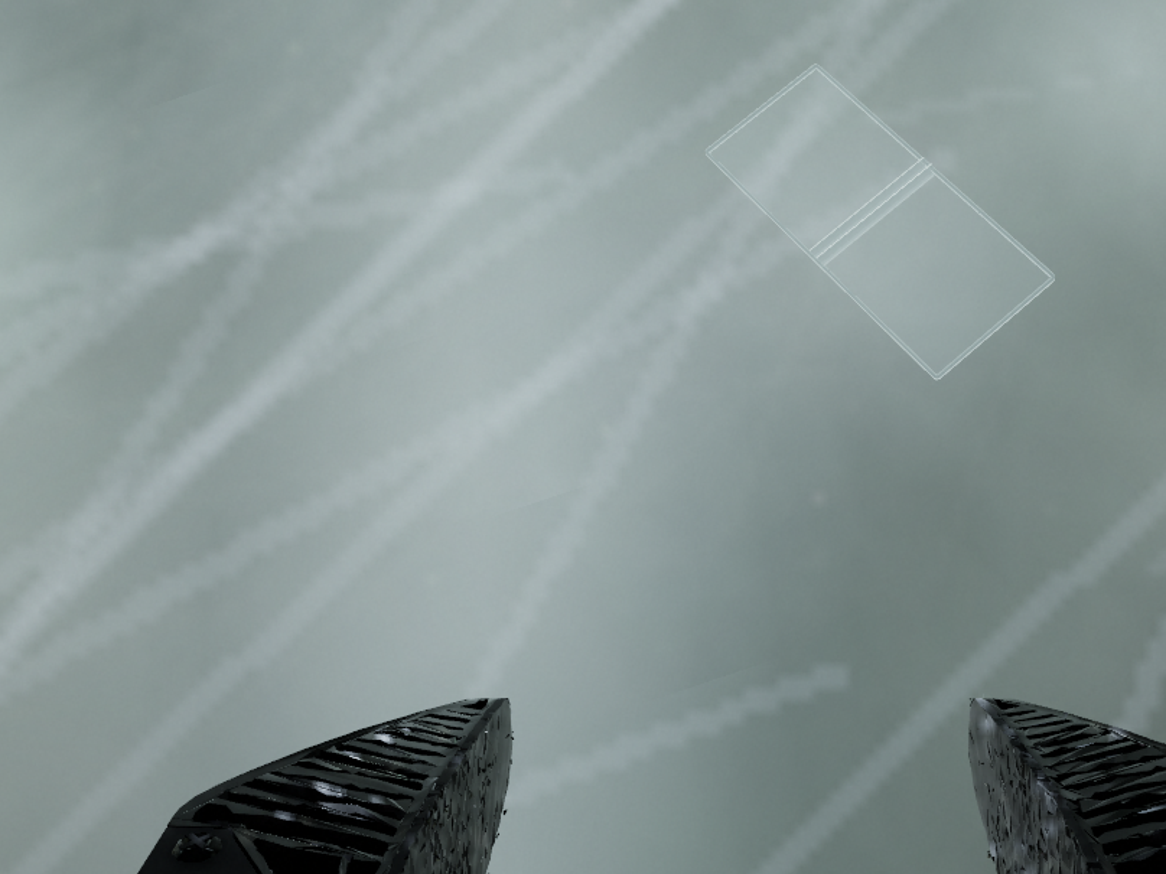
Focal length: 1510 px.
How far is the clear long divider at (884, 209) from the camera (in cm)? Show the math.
Actual size ≈ 4.6 cm
Edge pixels: (825, 271), (929, 164)
Size in the image = sqrt((929 - 825)^2 + (271 - 164)^2) = 149 px
Depth = focal length * actual size / size in the image = 1510 * 4.6 / 149 = 46.6 cm
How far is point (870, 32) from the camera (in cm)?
50.1
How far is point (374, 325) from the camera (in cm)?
48.0
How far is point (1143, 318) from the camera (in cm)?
43.1
